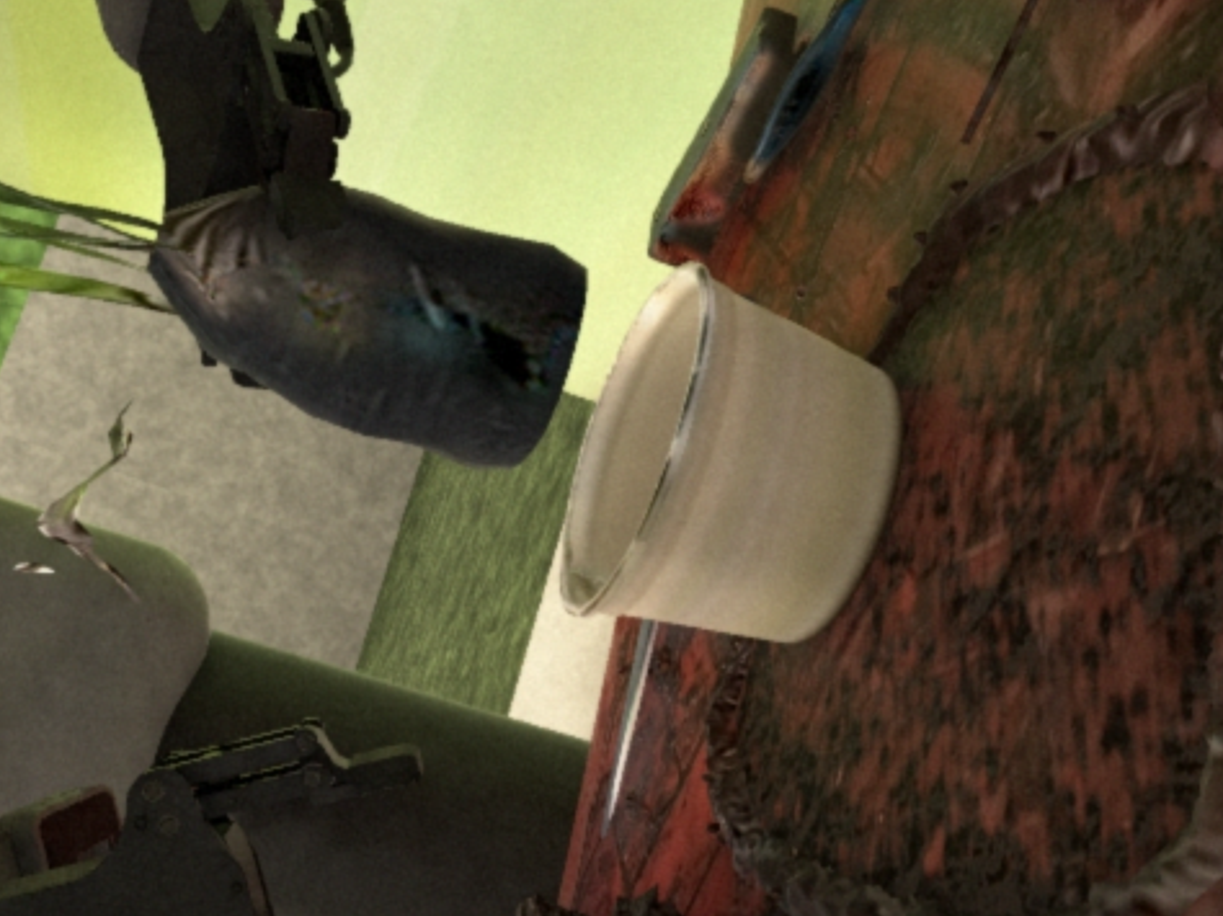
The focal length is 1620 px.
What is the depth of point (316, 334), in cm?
38.9
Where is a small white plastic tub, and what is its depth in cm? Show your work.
Pixel: (703, 499)
Edge pixels: (686, 626), (788, 320)
Apparent span = √((788 - 686)² + (626 - 320)²) = 323 px
Physical span ≈ 8.7 cm
Depth = focal length · physical span / apparent span = 1620 · 8.7 / 323 = 43.6 cm
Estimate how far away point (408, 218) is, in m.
0.401
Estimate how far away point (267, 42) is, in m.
0.409
